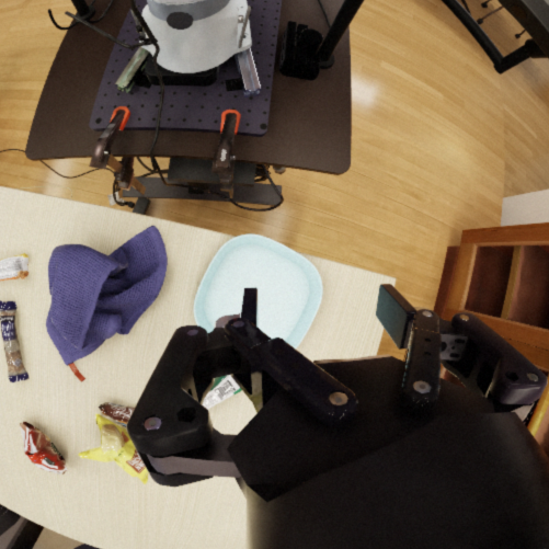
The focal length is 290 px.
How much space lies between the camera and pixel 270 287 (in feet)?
1.551

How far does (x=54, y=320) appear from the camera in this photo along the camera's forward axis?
0.335 m

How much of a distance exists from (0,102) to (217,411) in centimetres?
189.2

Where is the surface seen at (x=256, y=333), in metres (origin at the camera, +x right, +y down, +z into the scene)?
(-0.007, 0.023, 0.110)

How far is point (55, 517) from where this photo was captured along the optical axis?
1.392ft

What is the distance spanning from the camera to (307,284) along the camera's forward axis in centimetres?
48.4

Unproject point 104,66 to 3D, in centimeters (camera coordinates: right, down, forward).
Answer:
(-31.3, -38.3, 37.7)

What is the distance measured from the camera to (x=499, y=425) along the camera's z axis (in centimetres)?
3.8

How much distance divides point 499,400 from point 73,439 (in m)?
0.675

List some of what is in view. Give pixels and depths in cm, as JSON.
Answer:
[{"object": "snack bar", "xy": [13, 358], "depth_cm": 38.1}, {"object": "red white snack bag", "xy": [53, 459], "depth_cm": 37.3}, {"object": "purple-blue cloth", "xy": [86, 284], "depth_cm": 34.6}]

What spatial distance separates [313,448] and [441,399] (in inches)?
1.71

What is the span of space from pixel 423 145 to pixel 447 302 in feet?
2.667

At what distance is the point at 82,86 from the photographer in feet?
1.225

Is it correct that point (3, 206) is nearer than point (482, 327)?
No

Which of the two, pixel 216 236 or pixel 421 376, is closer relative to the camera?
pixel 421 376

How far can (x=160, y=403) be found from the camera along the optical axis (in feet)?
0.239

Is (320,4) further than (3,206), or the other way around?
(320,4)

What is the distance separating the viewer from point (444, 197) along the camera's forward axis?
131.8 centimetres
